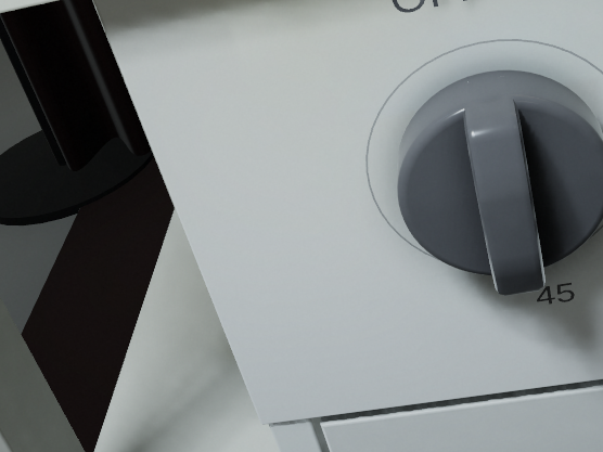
depth reading for point (540, 164)	0.179 m.
point (58, 131) distance from point (482, 91)	1.174 m.
point (534, 123) depth (from camera)	0.175 m.
estimated depth of point (373, 2)	0.178 m.
